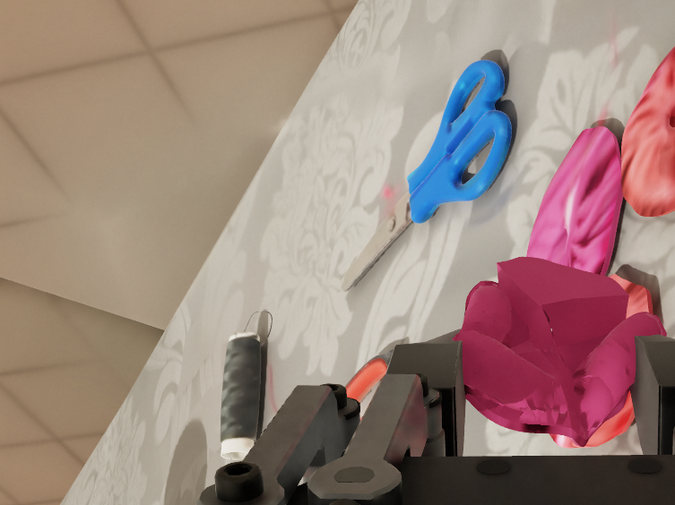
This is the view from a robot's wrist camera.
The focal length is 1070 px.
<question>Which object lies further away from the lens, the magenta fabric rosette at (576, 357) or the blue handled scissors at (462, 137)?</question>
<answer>the blue handled scissors</answer>
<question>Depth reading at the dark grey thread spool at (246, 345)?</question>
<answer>53.8 cm</answer>
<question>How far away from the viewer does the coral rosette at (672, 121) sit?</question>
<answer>28.6 cm</answer>
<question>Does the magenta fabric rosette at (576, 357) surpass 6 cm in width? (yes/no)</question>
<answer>no</answer>
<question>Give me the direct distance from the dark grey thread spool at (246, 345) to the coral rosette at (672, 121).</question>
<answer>31.1 cm</answer>
